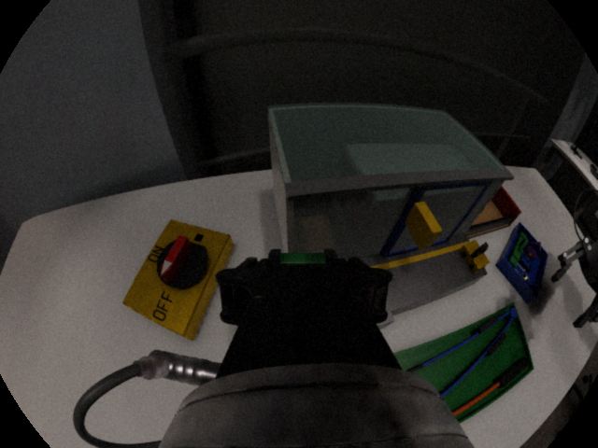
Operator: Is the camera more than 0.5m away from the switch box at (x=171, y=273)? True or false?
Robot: False
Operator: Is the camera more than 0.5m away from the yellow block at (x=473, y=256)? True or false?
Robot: False
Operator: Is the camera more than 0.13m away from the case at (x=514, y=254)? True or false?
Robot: True
